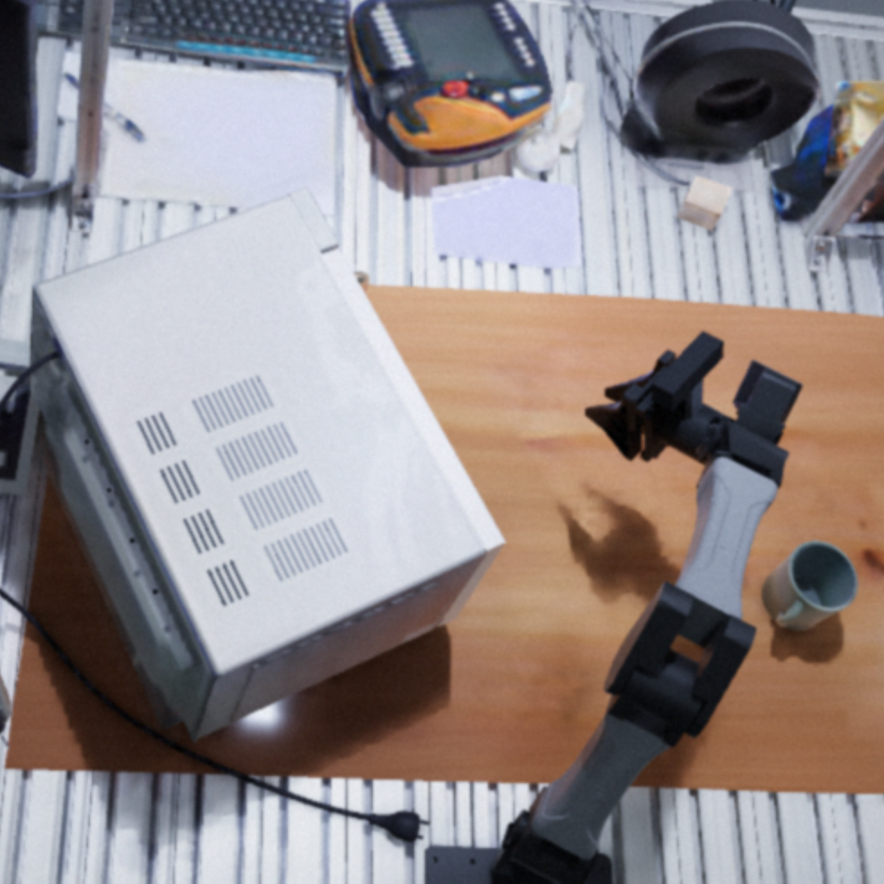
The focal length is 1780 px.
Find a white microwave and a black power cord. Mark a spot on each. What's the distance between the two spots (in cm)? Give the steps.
White microwave: at (359, 515), depth ≈ 174.6 cm
Black power cord: at (395, 821), depth ≈ 184.3 cm
Offset in the image plane ≈ 33.7 cm
Depth offset = 184.3 - 174.6 = 9.7 cm
Total distance = √(offset in the image plane² + depth offset²) = √(33.7² + 9.7²) = 35.1 cm
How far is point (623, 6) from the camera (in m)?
2.50
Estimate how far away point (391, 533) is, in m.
1.74
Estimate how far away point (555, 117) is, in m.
2.35
